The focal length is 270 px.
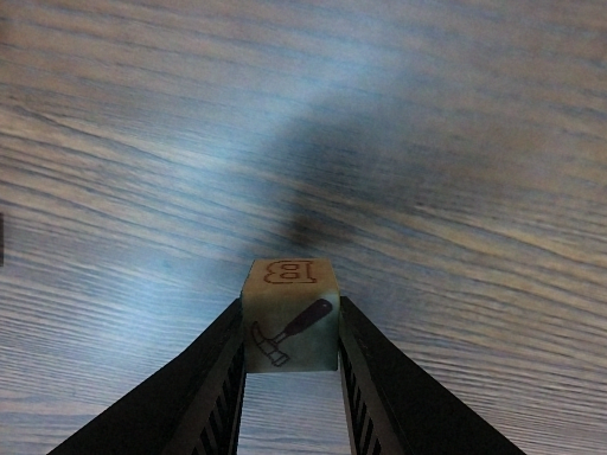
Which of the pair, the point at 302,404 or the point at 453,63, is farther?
the point at 302,404

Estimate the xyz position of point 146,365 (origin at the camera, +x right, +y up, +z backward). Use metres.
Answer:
(-0.092, -0.081, -0.159)

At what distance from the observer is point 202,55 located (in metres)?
0.117

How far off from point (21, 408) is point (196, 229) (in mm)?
161

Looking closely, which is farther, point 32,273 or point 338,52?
point 32,273

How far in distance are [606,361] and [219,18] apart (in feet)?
0.956

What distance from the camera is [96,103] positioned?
0.395 feet

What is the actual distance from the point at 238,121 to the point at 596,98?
0.169m

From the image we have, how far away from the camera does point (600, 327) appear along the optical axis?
164 mm

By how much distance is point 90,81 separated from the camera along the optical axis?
11.8 centimetres

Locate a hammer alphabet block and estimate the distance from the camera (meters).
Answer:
(272, 301), 0.081 meters

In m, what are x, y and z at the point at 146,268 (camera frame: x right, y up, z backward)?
(-0.083, -0.022, -0.142)

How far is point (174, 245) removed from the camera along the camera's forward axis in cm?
14.0

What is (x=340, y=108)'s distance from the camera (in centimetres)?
12.5

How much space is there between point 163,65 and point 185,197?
5.8 cm

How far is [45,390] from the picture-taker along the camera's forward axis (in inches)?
6.33

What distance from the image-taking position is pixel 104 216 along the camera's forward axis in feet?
0.440

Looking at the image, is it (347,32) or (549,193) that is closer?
(347,32)
